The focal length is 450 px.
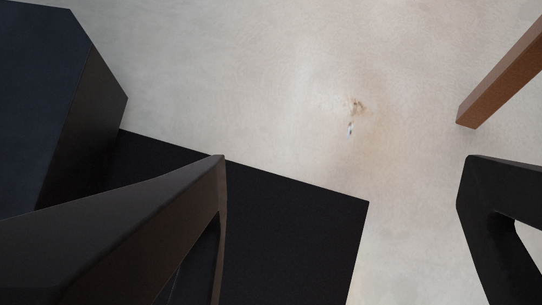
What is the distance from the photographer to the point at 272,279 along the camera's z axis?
0.880 meters

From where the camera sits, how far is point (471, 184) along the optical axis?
100 mm

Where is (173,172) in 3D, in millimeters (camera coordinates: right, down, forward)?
(-16, 3, 74)

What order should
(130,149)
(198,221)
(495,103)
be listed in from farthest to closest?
(130,149), (495,103), (198,221)

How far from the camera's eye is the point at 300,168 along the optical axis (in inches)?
37.84

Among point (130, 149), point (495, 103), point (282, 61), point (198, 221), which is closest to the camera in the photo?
point (198, 221)

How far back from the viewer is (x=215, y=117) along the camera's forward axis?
100.0cm

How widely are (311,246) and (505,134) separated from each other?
19.43 inches

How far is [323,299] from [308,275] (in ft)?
0.169

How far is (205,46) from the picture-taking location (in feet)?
3.475

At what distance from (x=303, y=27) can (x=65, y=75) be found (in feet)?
1.831

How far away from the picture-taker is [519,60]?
2.454 feet

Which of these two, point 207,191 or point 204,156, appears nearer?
point 207,191

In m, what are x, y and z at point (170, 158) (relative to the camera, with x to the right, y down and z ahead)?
(-0.215, 0.013, 0.965)

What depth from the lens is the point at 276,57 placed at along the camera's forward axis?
3.444 ft

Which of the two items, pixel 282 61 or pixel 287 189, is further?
pixel 282 61

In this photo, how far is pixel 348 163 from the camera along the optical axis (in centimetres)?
96.5

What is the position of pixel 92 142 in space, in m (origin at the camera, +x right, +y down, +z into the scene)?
(-0.329, -0.018, 0.830)

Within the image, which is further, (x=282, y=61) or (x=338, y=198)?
(x=282, y=61)

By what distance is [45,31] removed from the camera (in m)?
0.780

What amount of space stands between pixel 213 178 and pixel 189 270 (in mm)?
19

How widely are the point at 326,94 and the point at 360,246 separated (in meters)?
0.341

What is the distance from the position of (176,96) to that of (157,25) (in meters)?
0.196
